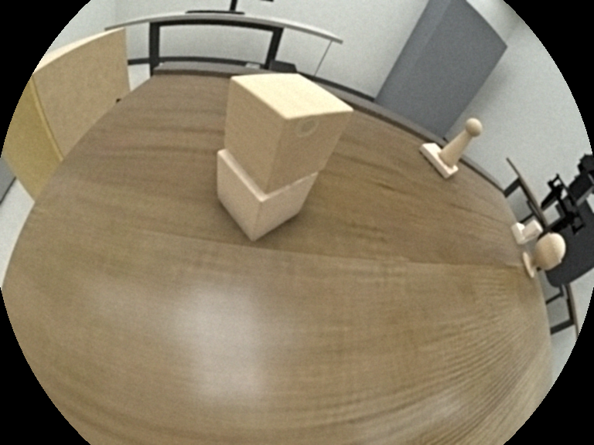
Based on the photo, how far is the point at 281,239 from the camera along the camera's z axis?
0.298 ft

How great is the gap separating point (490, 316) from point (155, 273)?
0.216 metres

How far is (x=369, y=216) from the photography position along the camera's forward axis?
114 mm

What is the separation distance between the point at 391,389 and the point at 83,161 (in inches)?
8.10

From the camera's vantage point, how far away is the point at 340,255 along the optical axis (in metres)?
0.095

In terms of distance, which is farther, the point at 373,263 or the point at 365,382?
the point at 373,263

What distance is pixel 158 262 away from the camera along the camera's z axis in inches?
2.70

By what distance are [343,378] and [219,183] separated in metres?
0.094

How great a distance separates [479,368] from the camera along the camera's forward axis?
0.075 m

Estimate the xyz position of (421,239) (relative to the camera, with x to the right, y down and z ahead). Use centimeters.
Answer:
(8.0, 1.1, 11.8)

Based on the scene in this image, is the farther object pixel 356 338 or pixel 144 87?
pixel 144 87

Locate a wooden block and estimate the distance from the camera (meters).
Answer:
(311,120), 0.048 meters

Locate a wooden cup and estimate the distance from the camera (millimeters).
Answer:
(530, 263), 164 millimeters

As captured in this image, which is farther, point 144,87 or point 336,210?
point 144,87

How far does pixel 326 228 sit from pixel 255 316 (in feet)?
0.173

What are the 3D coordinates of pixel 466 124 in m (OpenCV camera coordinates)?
(0.174, -0.100, 0.148)

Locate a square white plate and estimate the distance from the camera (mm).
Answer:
(432, 154), 184 mm

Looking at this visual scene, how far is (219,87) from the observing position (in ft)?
0.506

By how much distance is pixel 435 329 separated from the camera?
8.6cm

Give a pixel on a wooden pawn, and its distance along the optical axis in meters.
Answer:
[455, 150], 0.169 meters

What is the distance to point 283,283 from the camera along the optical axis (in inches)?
3.15
